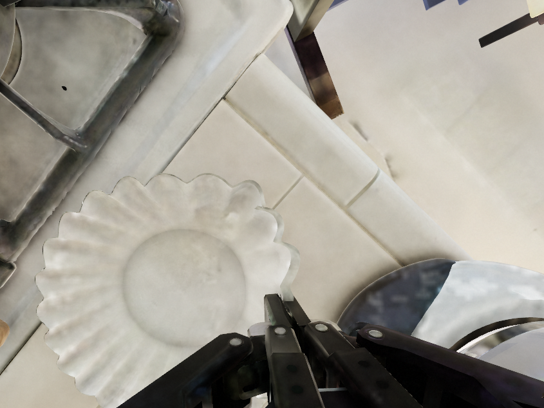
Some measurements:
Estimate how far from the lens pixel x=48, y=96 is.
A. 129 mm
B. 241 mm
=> B
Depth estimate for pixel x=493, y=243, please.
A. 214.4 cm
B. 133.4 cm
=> B
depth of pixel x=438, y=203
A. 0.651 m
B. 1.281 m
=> B
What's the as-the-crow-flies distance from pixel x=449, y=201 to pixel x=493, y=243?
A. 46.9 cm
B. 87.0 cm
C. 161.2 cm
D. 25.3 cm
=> D
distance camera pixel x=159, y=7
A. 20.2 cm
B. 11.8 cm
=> A
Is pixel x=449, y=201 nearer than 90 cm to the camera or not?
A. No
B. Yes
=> A
